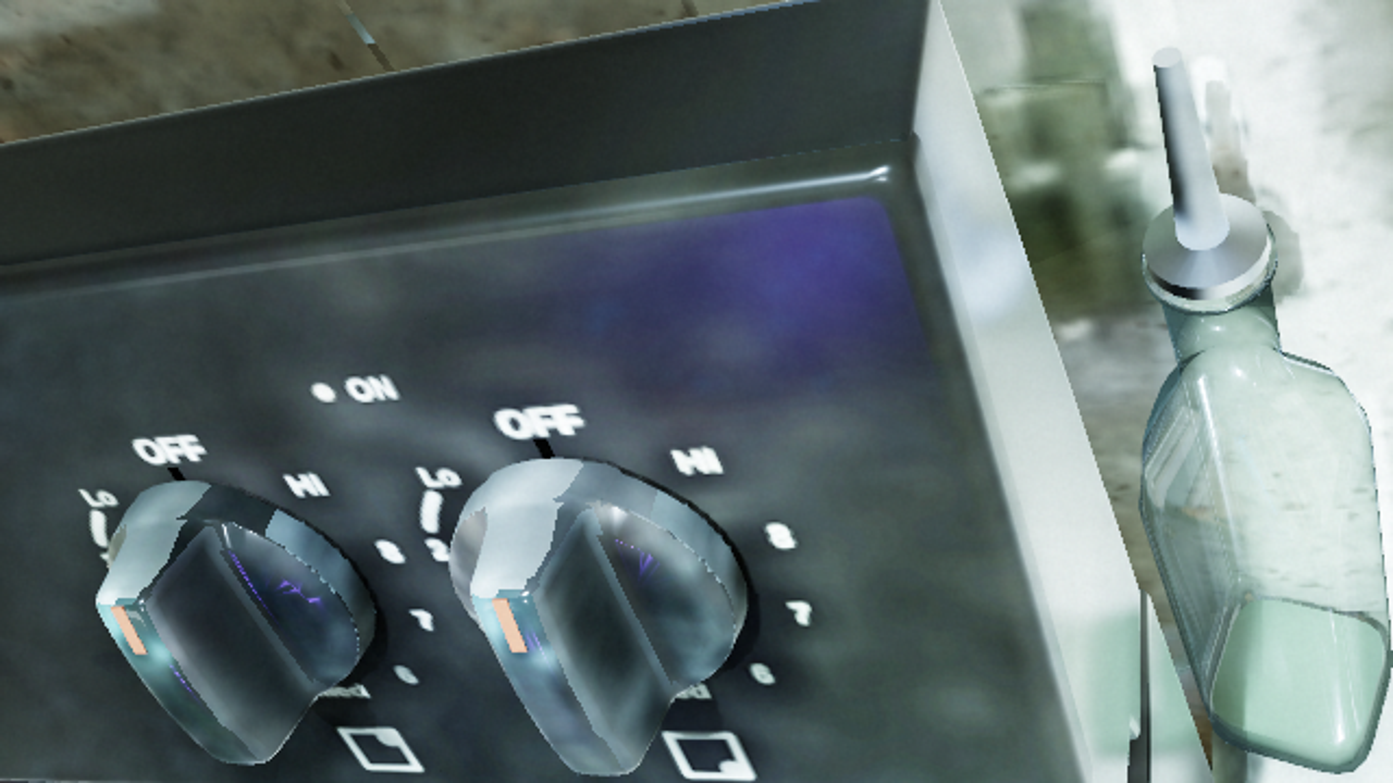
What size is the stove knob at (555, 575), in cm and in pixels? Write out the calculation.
Physical size: about 4.9 cm
Edges: (467, 502), (690, 687)
Apparent size = sqrt((690 - 467)^2 + (687 - 502)^2) = 290 px
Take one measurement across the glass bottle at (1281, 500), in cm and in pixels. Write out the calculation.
Physical size: about 5.9 cm
Edges: (1140, 515), (1377, 491)
Apparent size = sqrt((1377 - 1140)^2 + (515 - 491)^2) = 238 px
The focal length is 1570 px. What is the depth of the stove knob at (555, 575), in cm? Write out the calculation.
Distance = focal length * physical size / apparent size = 1570 * 4.9 / 290 = 26.5 cm
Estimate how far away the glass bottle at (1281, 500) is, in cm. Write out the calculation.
Distance = focal length * physical size / apparent size = 1570 * 5.9 / 238 = 38.9 cm
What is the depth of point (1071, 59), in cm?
31.4
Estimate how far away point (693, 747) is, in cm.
29.3
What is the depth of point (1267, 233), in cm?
30.4
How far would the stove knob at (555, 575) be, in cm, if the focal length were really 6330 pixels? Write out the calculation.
Distance = focal length * physical size / apparent size = 6330 * 4.9 / 290 = 107.0 cm
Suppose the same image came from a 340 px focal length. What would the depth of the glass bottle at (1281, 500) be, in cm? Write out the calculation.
Distance = focal length * physical size / apparent size = 340 * 5.9 / 238 = 8.4 cm
